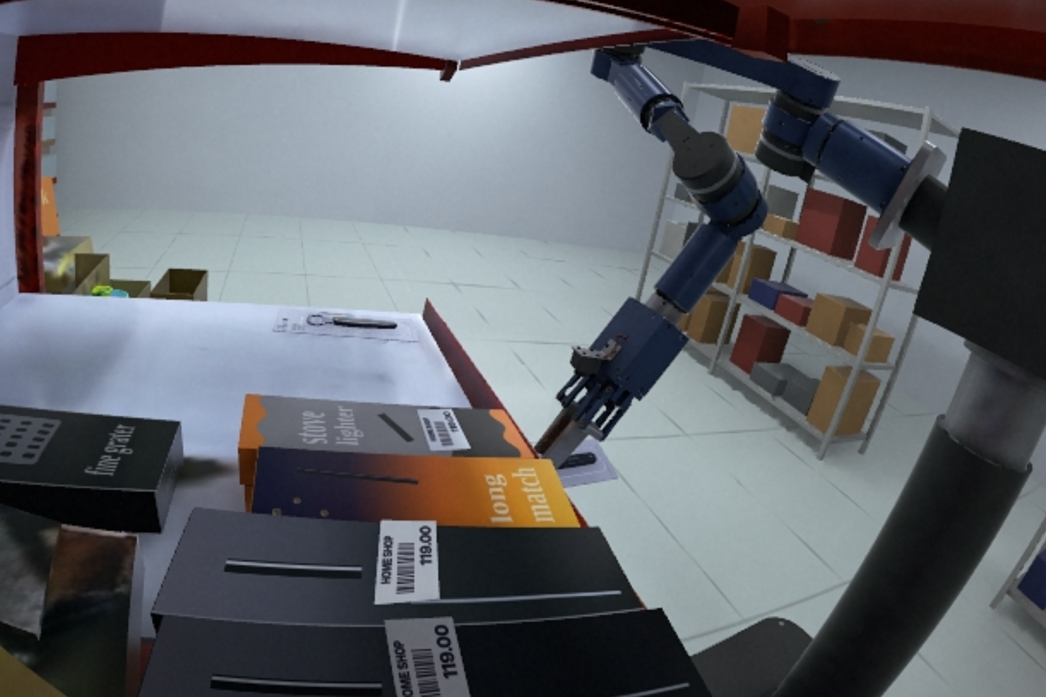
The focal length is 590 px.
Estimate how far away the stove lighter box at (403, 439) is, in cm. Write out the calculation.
Physical size ≈ 17.7 cm
Edge pixels: (239, 439), (522, 439)
Size in the image = 522 - 239 = 283 px
Depth = focal length · physical size / size in the image = 590 · 17.7 / 283 = 36.9 cm
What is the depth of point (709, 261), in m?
0.564
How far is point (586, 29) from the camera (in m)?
0.306
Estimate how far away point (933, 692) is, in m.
1.236
